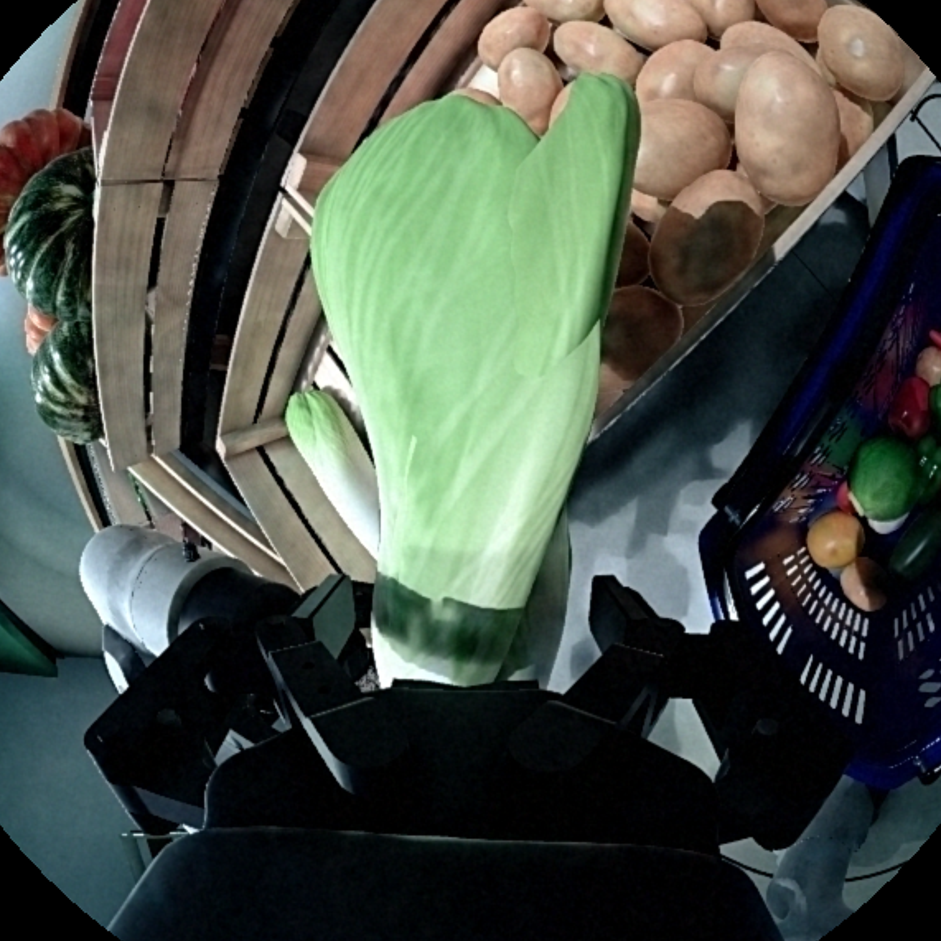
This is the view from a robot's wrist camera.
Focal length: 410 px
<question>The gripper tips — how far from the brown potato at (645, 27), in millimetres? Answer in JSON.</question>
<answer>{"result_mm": 402}</answer>
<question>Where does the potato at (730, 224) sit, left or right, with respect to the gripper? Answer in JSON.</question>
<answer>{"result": "right"}</answer>
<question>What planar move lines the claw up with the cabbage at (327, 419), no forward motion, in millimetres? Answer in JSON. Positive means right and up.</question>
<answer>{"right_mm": -202, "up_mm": 59}</answer>
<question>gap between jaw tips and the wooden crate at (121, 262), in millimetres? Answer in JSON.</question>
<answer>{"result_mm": 431}</answer>
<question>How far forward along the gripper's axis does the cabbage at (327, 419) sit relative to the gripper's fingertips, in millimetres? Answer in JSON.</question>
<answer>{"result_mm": 391}</answer>
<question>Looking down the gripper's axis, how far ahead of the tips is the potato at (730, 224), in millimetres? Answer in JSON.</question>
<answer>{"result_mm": 31}</answer>
